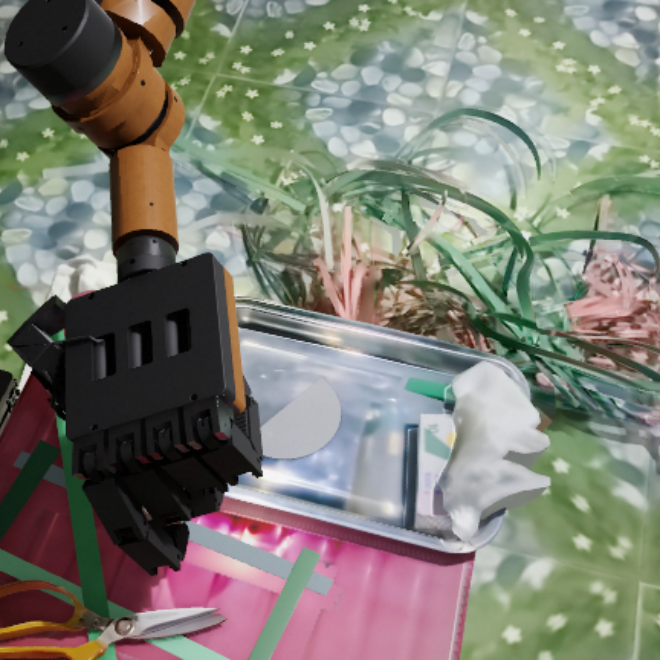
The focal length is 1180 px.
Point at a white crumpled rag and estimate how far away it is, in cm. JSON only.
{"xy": [485, 402], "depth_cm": 100.0}
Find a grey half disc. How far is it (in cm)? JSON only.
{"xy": [287, 434], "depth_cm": 102.3}
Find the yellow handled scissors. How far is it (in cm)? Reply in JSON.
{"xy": [152, 627], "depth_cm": 90.9}
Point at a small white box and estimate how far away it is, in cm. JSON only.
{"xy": [433, 448], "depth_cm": 98.8}
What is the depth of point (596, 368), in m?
1.496
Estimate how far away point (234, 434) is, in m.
0.793
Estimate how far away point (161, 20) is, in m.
0.913
